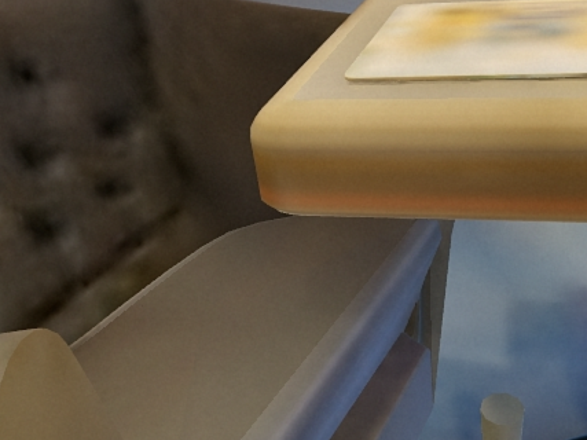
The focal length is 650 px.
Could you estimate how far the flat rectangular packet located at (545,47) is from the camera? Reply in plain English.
The flat rectangular packet located at (545,47) is at a depth of 19.5 centimeters.
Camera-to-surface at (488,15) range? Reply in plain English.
The estimated depth of the surface at (488,15) from the camera is 23.9 centimeters.
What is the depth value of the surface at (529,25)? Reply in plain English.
Judging by eye, the surface at (529,25) is 22.0 centimeters from the camera.
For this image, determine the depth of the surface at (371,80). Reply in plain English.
The range from the camera to the surface at (371,80) is 18.9 centimeters.
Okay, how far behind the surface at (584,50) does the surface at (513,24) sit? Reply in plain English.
Behind the surface at (584,50), at a greater camera distance, sits the surface at (513,24), by 3.7 centimeters.
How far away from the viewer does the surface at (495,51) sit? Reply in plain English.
The depth at the surface at (495,51) is 19.7 centimeters.
